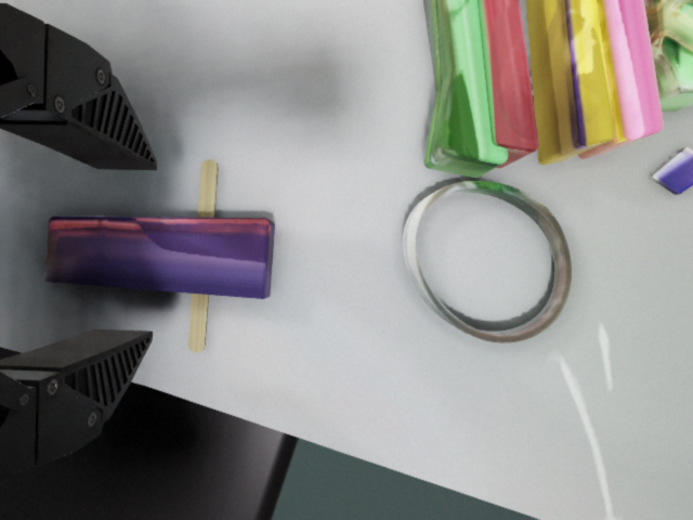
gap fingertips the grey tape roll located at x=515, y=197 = 7.7 inches
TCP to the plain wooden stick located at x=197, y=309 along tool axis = 1.7 inches
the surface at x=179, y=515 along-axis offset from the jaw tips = 6.7 inches
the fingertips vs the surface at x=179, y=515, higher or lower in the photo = higher
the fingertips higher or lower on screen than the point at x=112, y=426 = higher
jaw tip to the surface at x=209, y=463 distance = 9.9 inches
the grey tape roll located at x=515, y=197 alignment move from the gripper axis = 7.5 inches right, 1.1 inches up
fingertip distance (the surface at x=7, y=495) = 13.2 inches
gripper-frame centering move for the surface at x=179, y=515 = 1.5 inches left, 9.0 inches down
